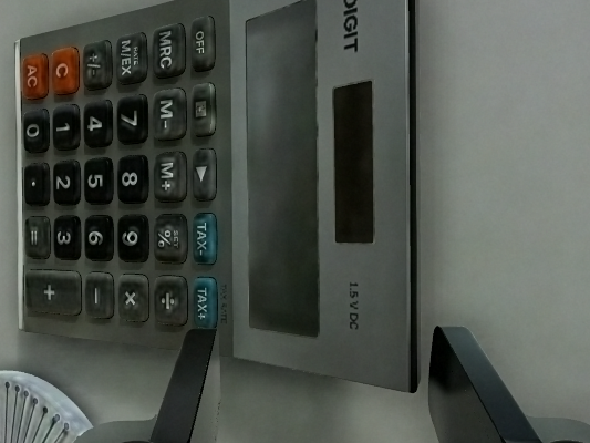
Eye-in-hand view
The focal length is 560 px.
Query: How far away from the viewer does the surface at <536, 165> sit?
a: 259mm
b: 135mm
c: 496mm
Result: b: 135mm
Query: What's the 3D distance the calculator seen at <241, 126> to the surface at <538, 304>?
a: 164mm
b: 86mm
Result: b: 86mm
Query: what depth is the calculator seen at <241, 126> at
a: 82mm
b: 148mm
Result: b: 148mm
